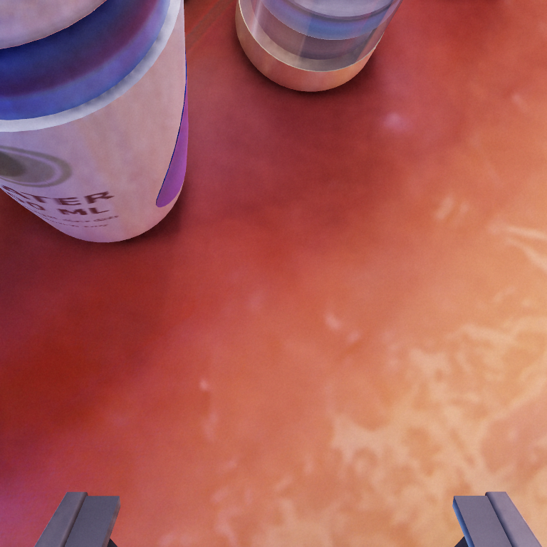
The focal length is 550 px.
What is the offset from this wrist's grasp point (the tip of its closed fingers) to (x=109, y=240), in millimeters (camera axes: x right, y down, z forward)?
(-71, -69, 87)

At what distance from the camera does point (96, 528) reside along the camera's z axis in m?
0.116

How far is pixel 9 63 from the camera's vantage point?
3.59 inches

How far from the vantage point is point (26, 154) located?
122mm

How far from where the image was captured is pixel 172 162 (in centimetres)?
18.2

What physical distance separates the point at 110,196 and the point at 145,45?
0.211ft

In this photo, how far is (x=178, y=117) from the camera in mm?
161

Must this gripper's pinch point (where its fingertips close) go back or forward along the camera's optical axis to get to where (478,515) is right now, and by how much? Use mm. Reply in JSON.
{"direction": "back", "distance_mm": 21}

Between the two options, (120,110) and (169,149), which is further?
(169,149)

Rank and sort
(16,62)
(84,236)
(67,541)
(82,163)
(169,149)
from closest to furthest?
(16,62) < (67,541) < (82,163) < (169,149) < (84,236)

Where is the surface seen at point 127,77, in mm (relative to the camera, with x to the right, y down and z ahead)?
(-30, -40, 113)

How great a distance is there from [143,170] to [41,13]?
0.262 feet

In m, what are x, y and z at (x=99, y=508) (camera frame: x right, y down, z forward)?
(-0.038, 0.052, 0.122)

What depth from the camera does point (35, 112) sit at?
0.107 meters

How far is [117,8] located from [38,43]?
0.049ft

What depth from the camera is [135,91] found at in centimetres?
11.7

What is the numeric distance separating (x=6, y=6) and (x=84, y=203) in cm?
9.1

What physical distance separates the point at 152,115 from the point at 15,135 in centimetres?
3.4

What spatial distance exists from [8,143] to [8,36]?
0.117ft

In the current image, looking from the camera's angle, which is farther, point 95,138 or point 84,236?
point 84,236

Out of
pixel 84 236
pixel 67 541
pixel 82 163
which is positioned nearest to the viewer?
pixel 67 541

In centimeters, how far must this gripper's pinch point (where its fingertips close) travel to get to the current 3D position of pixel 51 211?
11.0

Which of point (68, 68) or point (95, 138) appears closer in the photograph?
point (68, 68)

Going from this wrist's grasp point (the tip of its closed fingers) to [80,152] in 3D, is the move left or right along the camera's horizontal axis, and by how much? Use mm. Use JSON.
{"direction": "left", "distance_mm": 48}

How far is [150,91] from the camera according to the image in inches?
4.88

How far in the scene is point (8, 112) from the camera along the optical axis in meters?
0.106

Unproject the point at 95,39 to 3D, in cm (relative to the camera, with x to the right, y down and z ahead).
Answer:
(-3.1, -4.1, 9.6)
